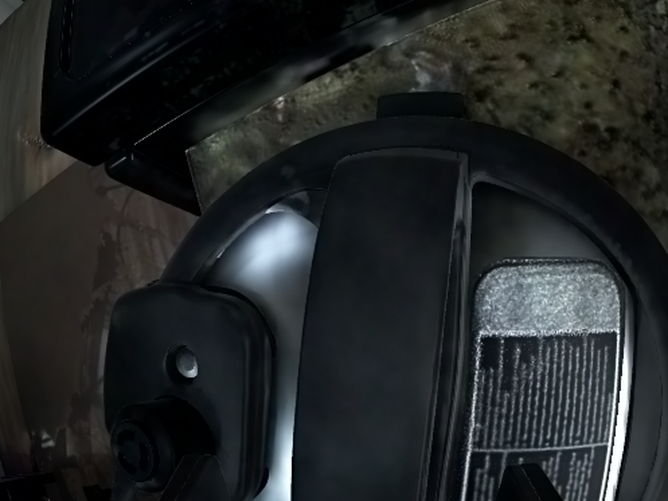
Looking down the gripper's axis, how far ahead of the tips is the surface at (237,305)? Reply in plain English.
=> Something like 52 mm.
Looking down the gripper's axis, how far ahead of the tips is the surface at (480,391)? Reply in plain English.
=> Something like 32 mm.
Looking down the gripper's axis, how far ahead of the tips is the surface at (112,97)? Reply in plain English.
=> Something like 107 mm.
what in-plane offset gets the end effector aligned with the surface at (237,305) in the wrist cam view
Reply in plain English.
=> 40 mm left and 19 mm up, roughly.
Give the horizontal offset in the image from the fingertips to the surface at (112,97). Reply in plain English.
=> 116 mm left to line up with the surface at (112,97).
How far is the surface at (480,391) displaced sideways from the gripper fingers? Reply in plain English.
=> Roughly 35 mm right for the surface at (480,391).
Which vertical adjustment, up or down in the camera picture, aims the jaws straight at the surface at (112,97)? Reply in plain English.
=> Up, in the image.
